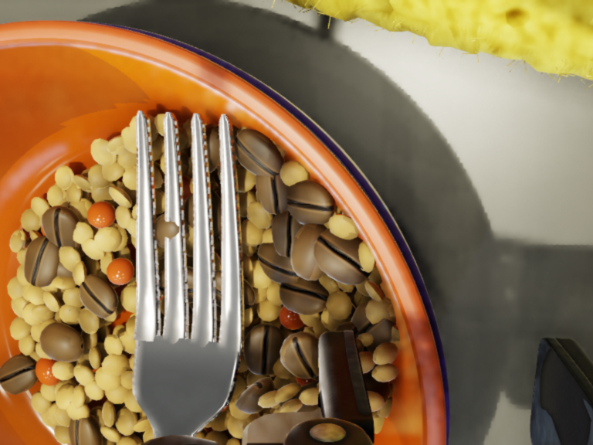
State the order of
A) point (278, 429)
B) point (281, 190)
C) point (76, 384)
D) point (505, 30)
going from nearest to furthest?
point (278, 429)
point (505, 30)
point (281, 190)
point (76, 384)

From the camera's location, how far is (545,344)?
167 mm

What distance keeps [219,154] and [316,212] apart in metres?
0.03

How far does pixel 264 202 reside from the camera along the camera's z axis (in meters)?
0.19

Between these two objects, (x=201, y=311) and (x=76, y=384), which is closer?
(x=201, y=311)

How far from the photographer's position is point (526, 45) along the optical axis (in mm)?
162

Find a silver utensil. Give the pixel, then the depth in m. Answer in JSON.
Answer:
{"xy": [182, 388], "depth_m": 0.195}

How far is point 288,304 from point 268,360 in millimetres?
16

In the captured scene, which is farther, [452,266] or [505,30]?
[452,266]

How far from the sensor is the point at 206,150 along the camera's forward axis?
0.19 m

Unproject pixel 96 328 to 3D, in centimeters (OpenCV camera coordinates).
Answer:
(-4.6, 2.4, 20.8)

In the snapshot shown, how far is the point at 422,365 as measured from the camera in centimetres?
15.3

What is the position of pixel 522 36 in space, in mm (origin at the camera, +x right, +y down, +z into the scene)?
(40, -33, 160)

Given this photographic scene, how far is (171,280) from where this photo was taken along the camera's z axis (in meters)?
0.20

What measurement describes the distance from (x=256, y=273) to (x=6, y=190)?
66 millimetres

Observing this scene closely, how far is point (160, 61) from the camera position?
15.4 cm

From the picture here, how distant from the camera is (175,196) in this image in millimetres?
192

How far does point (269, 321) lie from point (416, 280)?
0.05 meters
